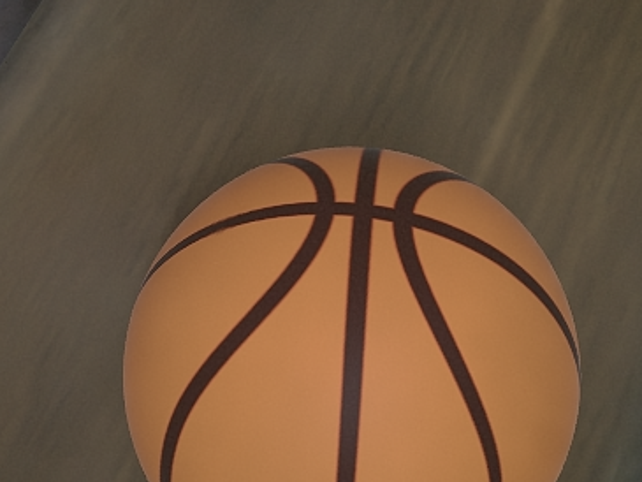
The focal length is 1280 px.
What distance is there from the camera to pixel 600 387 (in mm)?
383

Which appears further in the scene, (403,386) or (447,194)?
(447,194)

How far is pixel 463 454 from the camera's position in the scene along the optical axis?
10.99 inches

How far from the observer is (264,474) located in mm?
279

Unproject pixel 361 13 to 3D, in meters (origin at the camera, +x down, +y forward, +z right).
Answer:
(-0.081, 0.455, 0.014)

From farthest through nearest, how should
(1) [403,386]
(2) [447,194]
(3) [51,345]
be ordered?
(3) [51,345] → (2) [447,194] → (1) [403,386]

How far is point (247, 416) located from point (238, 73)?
0.196m

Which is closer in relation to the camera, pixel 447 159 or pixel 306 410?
pixel 306 410

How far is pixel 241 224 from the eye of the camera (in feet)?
0.969

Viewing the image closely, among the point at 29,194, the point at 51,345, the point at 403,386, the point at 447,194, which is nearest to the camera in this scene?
the point at 403,386

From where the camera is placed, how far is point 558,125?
42.6 centimetres

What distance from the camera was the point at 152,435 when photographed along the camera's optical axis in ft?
0.980

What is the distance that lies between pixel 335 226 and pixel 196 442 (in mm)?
58

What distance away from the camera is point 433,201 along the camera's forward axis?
29.7cm

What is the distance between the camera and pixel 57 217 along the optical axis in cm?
42.7

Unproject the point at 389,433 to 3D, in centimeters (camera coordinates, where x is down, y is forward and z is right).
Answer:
(4.1, 27.4, 1.5)

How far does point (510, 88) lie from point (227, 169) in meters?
0.100

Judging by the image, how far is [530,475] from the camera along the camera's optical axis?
294 mm

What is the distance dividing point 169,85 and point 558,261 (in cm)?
14.8

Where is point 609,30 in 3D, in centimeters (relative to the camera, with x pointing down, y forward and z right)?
(-7.2, 44.2, 9.9)

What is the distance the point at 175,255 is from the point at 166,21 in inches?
6.98

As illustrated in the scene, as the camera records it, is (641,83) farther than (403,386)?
Yes

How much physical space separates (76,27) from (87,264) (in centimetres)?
9.8
